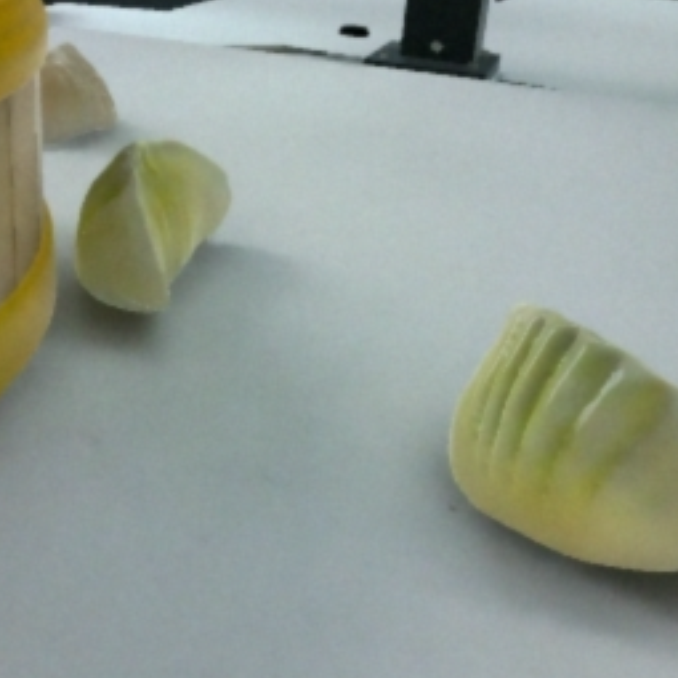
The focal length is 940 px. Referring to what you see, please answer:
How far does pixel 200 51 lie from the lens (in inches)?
17.72

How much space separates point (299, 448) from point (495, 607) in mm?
42

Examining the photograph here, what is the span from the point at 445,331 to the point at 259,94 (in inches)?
8.33

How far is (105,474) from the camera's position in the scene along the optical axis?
0.471ft

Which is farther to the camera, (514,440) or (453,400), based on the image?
(453,400)

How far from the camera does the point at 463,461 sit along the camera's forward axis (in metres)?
0.148

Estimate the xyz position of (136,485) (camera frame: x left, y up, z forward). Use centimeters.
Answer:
(3.1, -2.2, 14.2)

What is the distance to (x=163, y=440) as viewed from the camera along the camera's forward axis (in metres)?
0.154

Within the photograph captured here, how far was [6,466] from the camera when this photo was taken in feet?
0.468

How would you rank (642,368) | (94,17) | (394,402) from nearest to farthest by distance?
1. (642,368)
2. (394,402)
3. (94,17)

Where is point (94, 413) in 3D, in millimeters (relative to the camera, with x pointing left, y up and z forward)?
(42, -13, 158)

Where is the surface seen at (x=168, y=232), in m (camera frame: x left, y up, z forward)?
(0.037, 0.023, 0.198)

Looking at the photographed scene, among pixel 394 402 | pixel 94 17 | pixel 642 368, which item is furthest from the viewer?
pixel 94 17

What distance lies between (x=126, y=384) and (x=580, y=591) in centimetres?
8.3

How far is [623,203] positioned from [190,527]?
0.659 ft

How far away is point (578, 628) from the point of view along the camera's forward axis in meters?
0.127

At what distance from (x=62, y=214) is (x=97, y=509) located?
4.85 inches

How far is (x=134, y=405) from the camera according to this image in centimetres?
16.2

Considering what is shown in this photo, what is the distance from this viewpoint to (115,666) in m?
0.112

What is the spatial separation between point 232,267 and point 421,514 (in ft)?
0.308

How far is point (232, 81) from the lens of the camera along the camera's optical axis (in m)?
0.397

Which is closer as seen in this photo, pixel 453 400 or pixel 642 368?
pixel 642 368
